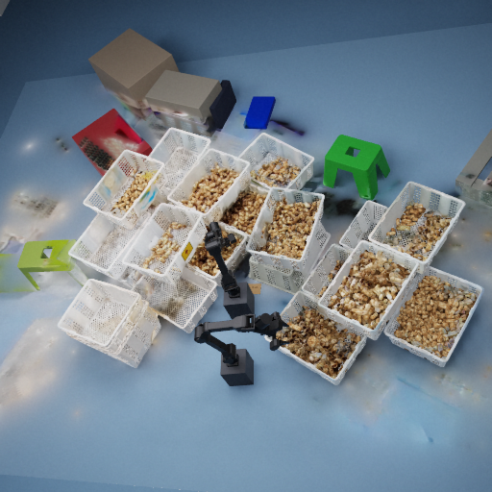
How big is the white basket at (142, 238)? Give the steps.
True size ≈ 48.5 cm
Opposite edges: (146, 275), (187, 208)
Size in pixels = √((187 - 146)² + (275 - 208)²) = 79 px
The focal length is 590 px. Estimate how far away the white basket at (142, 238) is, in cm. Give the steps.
Distance = focal length × true size / size in pixels = 590 × 48.5 / 79 = 362.2 cm
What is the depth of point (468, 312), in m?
3.108
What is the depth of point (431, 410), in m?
2.982
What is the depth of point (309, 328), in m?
3.291
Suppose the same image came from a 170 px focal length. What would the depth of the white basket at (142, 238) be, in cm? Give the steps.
Distance = focal length × true size / size in pixels = 170 × 48.5 / 79 = 104.4 cm
